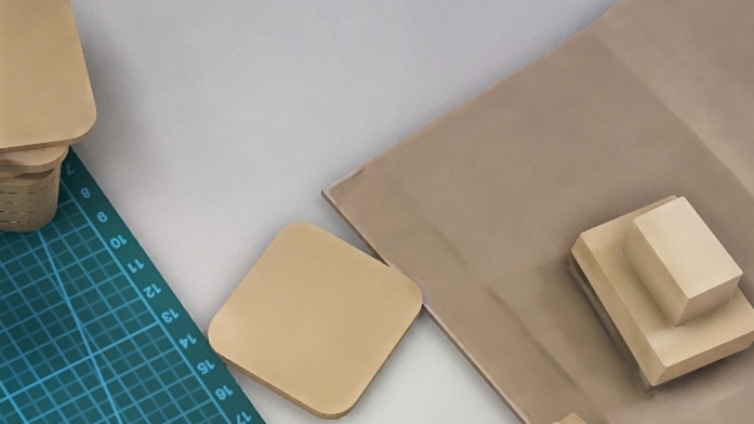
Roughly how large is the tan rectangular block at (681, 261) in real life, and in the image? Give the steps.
Real size ≈ 3.5 cm
Endpoints: (648, 212), (714, 309)
Apparent size = √((714 − 648)² + (309 − 212)²) = 117 px
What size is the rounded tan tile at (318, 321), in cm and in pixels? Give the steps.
Real size ≈ 5.0 cm
Endpoints: (244, 278), (386, 361)
Apparent size = √((386 − 244)² + (361 − 278)²) = 164 px
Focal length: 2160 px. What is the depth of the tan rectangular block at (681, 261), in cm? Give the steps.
Depth = focal length × real size ÷ apparent size = 2160 × 3.5 ÷ 117 = 64.6 cm
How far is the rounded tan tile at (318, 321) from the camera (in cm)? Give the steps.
Depth = focal length × real size ÷ apparent size = 2160 × 5.0 ÷ 164 = 65.9 cm
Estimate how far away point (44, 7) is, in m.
0.648
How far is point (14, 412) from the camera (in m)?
0.623
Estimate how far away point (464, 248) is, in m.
0.673
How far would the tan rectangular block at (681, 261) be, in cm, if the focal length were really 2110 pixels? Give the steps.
Depth = focal length × real size ÷ apparent size = 2110 × 3.5 ÷ 117 = 63.1 cm
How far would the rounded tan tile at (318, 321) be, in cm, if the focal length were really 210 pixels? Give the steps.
Depth = focal length × real size ÷ apparent size = 210 × 5.0 ÷ 164 = 6.4 cm
